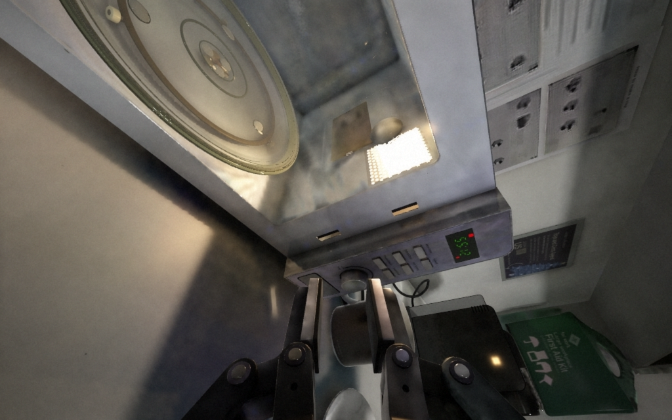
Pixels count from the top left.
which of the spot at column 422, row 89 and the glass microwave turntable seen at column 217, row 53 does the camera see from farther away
the glass microwave turntable seen at column 217, row 53
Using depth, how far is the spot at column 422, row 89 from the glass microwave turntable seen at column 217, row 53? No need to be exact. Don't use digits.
nine inches
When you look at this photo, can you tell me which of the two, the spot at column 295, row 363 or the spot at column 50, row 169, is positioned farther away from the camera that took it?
the spot at column 50, row 169
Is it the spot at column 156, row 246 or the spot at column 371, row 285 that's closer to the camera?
the spot at column 371, row 285
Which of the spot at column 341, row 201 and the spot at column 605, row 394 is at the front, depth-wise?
the spot at column 341, row 201
